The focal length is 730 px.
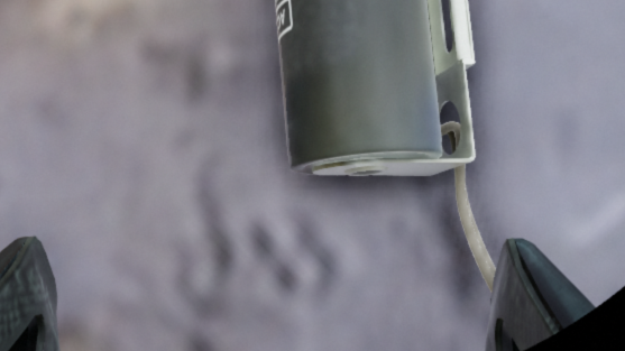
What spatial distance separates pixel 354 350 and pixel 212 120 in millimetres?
67

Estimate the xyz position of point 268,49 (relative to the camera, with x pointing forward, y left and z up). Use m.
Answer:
(0.188, 0.011, 0.032)

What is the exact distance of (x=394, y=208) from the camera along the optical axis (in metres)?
0.181

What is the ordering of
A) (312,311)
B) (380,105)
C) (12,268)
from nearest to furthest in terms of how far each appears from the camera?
(12,268), (380,105), (312,311)

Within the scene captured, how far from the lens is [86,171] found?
0.187 meters

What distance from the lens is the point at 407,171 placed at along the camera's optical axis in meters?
0.170

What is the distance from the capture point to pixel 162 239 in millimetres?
183

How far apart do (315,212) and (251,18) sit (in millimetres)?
53

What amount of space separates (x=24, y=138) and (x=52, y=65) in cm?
2.0

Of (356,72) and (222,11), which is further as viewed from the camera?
(222,11)

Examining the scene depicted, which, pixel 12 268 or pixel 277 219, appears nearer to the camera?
pixel 12 268

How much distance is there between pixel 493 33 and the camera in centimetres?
18.5

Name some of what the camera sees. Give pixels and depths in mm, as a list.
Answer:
- dark grey cylinder [392, 91]: 150 mm

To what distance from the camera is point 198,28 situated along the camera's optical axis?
190 millimetres

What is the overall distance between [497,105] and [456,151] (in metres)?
0.023

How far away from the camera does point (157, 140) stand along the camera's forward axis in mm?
187

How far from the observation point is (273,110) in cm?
18.6

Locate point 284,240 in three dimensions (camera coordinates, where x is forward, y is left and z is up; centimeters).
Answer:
(18.2, 0.7, -1.6)
